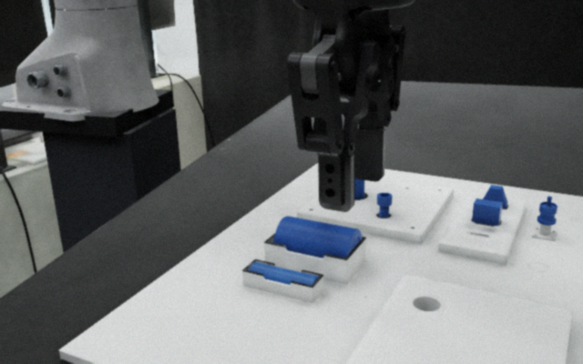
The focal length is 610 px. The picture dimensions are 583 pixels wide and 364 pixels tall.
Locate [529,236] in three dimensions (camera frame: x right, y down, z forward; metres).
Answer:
(0.193, 0.044, 0.496)

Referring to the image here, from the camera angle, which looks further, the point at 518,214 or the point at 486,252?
the point at 518,214

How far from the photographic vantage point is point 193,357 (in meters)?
0.358

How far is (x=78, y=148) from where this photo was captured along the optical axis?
0.863 meters

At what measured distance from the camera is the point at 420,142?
0.763m

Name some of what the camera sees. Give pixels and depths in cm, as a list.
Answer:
- small blue peg (383, 202): 50.9 cm
- blue stepped cylinder (549, 213): 48.2 cm
- large blue cylinder (297, 235): 44.4 cm
- thin blue rod (284, 274): 41.8 cm

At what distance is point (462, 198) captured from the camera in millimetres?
572

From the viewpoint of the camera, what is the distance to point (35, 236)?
1.434 meters

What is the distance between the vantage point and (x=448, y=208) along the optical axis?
551 millimetres

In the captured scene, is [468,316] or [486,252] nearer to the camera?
[468,316]

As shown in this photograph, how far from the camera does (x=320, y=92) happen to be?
0.329 metres

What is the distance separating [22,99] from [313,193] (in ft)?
1.707

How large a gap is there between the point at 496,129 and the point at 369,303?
1.575ft

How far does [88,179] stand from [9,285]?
0.675 metres

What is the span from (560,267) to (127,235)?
1.148ft

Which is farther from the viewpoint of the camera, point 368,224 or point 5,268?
point 5,268

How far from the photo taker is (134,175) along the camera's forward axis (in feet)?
2.799

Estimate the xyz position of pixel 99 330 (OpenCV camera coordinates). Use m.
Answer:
(-0.121, 0.094, 0.385)
